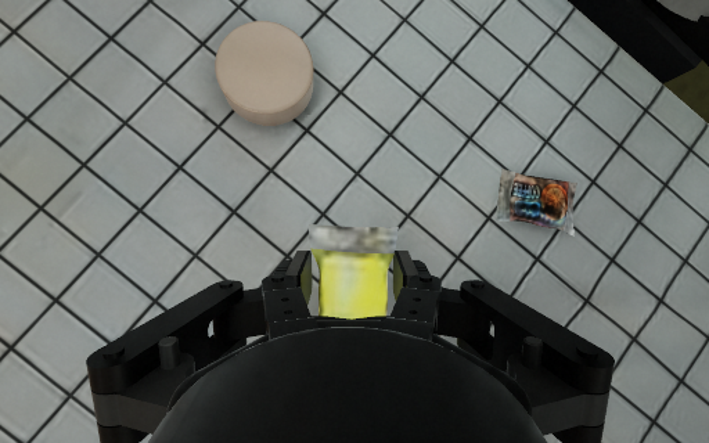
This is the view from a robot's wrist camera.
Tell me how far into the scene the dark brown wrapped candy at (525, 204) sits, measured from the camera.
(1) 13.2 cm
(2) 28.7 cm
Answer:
(2) 28.7 cm
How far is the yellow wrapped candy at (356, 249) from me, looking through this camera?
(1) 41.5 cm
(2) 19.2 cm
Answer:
(2) 19.2 cm
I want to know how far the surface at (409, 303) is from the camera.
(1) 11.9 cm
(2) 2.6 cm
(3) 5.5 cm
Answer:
(1) 11.9 cm
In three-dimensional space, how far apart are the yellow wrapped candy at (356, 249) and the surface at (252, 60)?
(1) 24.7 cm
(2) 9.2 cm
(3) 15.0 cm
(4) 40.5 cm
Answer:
(3) 15.0 cm
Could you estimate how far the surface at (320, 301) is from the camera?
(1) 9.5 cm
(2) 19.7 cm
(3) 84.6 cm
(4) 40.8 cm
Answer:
(2) 19.7 cm
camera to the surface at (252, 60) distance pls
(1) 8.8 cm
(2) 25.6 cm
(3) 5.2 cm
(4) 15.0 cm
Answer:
(2) 25.6 cm
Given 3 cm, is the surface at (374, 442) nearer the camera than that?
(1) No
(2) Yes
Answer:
(1) No
